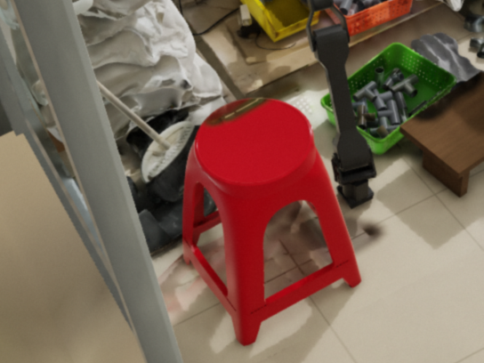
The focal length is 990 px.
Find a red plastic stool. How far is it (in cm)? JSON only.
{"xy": [277, 138], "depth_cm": 188.1}
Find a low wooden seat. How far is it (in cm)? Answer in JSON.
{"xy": [454, 155], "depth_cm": 219.8}
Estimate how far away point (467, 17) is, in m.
2.56
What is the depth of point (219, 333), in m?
2.15
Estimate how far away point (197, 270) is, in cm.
218.8
